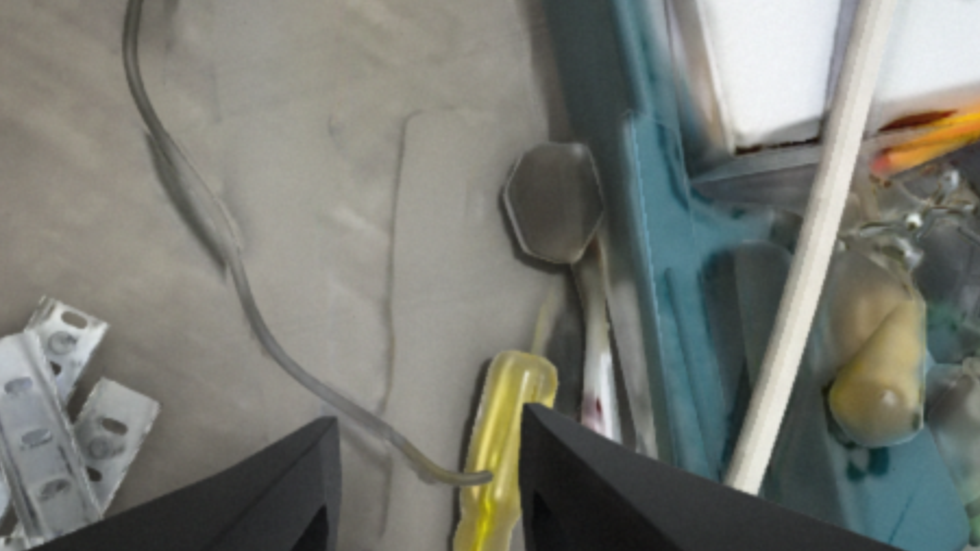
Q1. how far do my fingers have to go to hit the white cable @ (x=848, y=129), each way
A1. Right: 99mm, up: 39mm, forward: 74mm.

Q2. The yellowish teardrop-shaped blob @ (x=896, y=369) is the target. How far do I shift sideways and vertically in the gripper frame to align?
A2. Right: 116mm, down: 17mm.

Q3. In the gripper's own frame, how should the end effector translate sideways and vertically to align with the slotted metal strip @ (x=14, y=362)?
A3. Left: 100mm, down: 13mm.

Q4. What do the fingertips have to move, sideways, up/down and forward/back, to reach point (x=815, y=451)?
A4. Right: 104mm, down: 44mm, forward: 62mm.

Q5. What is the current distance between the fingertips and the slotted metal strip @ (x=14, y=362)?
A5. About 114mm.

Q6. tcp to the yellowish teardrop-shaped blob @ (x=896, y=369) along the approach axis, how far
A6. About 59mm.

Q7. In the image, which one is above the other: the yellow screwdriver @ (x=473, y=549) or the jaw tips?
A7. The jaw tips.

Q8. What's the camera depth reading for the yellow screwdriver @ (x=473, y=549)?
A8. About 184mm.

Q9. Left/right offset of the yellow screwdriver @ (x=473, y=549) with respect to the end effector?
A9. Right: 12mm.

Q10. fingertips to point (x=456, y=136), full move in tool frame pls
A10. Right: 7mm, up: 31mm, forward: 115mm.

